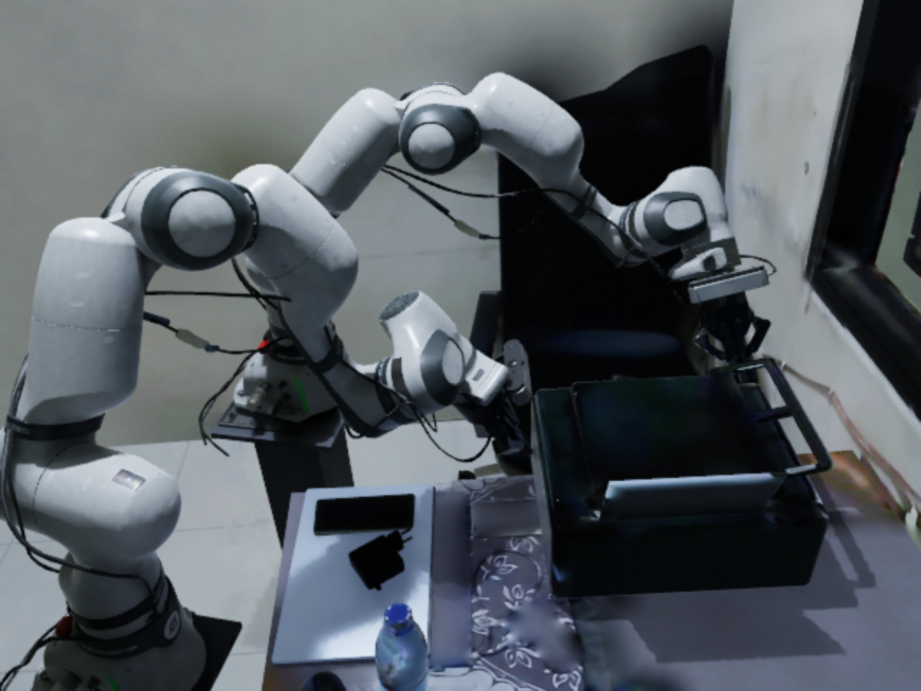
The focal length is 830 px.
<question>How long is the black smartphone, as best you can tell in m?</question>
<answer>Roughly 0.16 m</answer>
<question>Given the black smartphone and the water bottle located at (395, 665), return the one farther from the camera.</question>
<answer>The black smartphone</answer>
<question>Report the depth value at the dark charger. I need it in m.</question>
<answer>Roughly 1.21 m</answer>
